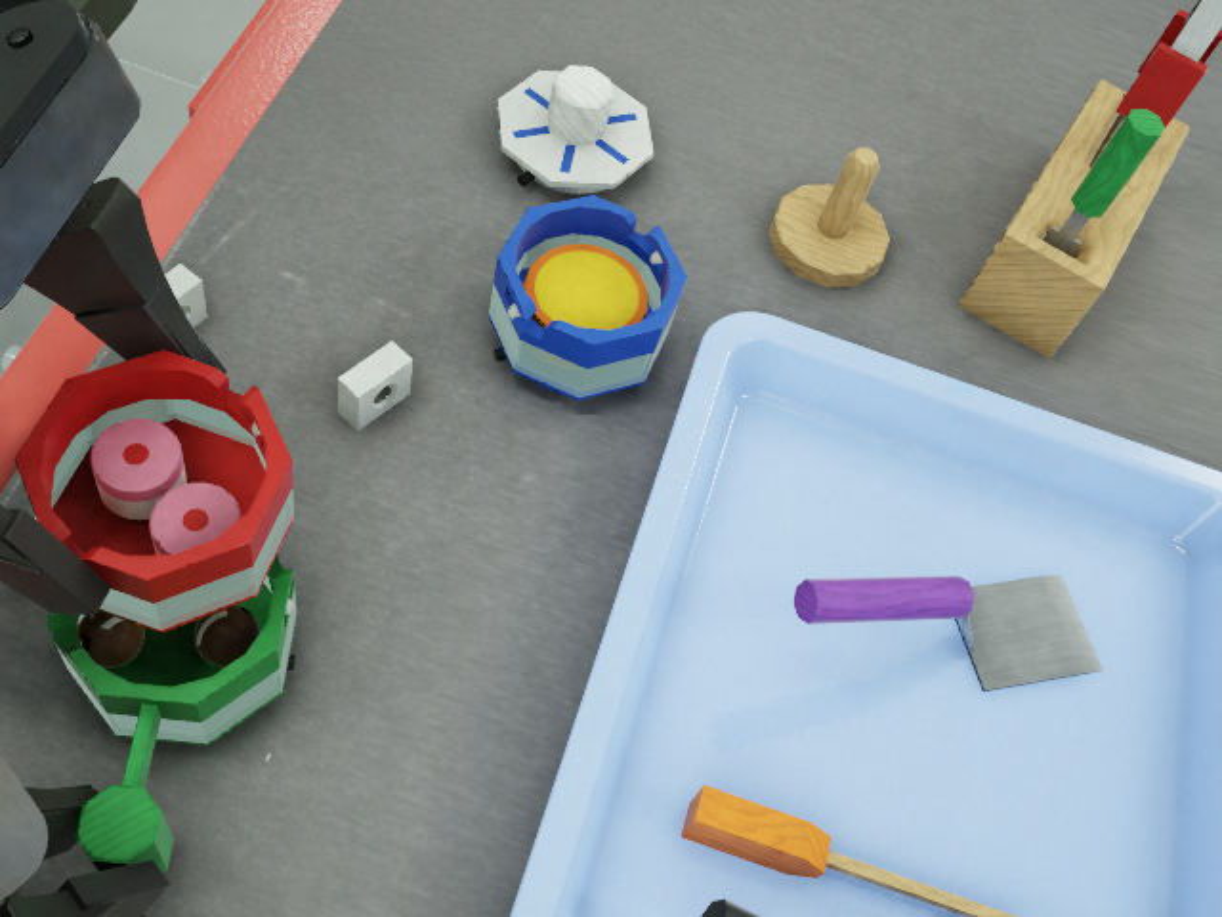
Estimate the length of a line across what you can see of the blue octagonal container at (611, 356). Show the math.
Real size ≈ 8.7 cm
Opposite edges: (538, 383), (626, 208)
Size in the image = √((626 - 538)² + (383 - 208)²) = 196 px
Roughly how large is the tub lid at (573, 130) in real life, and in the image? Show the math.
Real size ≈ 5.9 cm
Opposite edges: (563, 68), (584, 192)
Size in the image = √((584 - 563)² + (192 - 68)²) = 126 px
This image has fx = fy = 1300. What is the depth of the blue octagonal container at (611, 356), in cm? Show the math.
Depth = focal length · real size / size in the image = 1300 · 8.7 / 196 = 57.7 cm
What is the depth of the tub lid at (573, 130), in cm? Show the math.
Depth = focal length · real size / size in the image = 1300 · 5.9 / 126 = 60.9 cm
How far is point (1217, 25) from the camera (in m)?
0.581
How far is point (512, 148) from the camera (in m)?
0.632
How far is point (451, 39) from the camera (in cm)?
68.7
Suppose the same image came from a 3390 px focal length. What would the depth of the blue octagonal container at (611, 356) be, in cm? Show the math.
Depth = focal length · real size / size in the image = 3390 · 8.7 / 196 = 150.5 cm
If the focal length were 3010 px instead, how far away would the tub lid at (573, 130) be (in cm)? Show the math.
Depth = focal length · real size / size in the image = 3010 · 5.9 / 126 = 140.9 cm
